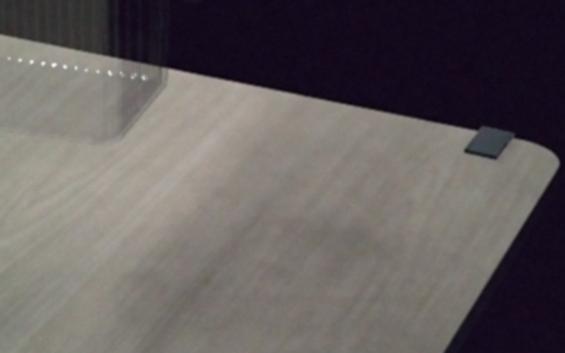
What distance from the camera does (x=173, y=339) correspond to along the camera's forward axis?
51.89 inches

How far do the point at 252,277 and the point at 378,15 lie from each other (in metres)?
1.067

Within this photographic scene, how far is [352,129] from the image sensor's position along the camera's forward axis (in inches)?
62.02

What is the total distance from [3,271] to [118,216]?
9.4 centimetres

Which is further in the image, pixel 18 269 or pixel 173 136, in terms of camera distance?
pixel 173 136

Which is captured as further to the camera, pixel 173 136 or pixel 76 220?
pixel 173 136

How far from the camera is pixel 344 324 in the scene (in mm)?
1346

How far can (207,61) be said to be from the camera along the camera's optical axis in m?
2.491

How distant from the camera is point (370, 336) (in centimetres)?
133.7

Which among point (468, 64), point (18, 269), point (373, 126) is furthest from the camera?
point (468, 64)

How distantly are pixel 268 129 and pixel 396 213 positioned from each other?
12.7cm

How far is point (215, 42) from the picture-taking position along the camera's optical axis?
2.478m

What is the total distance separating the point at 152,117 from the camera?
1568mm

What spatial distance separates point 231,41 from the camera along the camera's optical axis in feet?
8.088

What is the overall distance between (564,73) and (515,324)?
263 mm

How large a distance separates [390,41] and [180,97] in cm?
85.4

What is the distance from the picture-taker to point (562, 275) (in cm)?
246.9

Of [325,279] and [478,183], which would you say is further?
[478,183]

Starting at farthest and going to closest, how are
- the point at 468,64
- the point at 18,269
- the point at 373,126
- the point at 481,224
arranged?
the point at 468,64 → the point at 373,126 → the point at 481,224 → the point at 18,269

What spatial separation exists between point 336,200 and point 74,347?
0.236 meters

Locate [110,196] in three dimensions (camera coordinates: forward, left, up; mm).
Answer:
(1465, 96, -11)

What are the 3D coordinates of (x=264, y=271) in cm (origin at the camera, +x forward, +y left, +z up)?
(139.5, 1.0, -5.0)

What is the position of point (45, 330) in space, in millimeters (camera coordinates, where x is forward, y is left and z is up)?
(1316, 119, -77)
